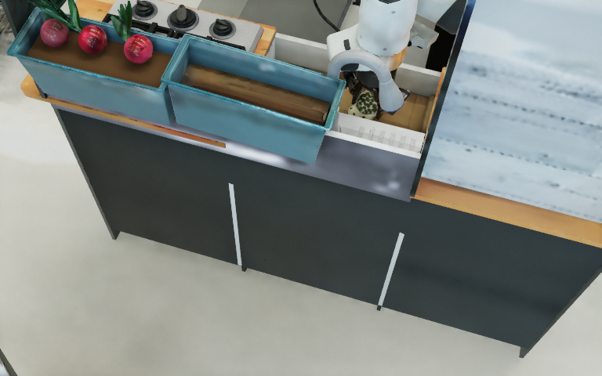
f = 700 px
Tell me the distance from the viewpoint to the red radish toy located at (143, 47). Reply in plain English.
Approximately 108.4 cm.
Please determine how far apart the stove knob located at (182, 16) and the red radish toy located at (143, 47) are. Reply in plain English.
The distance is about 26.2 cm.
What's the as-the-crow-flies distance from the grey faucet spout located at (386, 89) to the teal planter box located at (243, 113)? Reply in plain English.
It's about 22.0 cm.
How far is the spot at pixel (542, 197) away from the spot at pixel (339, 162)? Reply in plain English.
Around 33.2 cm.
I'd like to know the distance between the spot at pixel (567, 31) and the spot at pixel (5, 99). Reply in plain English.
roughly 162.9 cm
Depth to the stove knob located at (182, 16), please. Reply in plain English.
132.2 cm from the camera.
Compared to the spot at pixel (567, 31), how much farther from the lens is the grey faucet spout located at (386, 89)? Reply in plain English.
Approximately 22.8 cm.
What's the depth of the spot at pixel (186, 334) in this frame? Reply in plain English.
Approximately 163.2 cm.
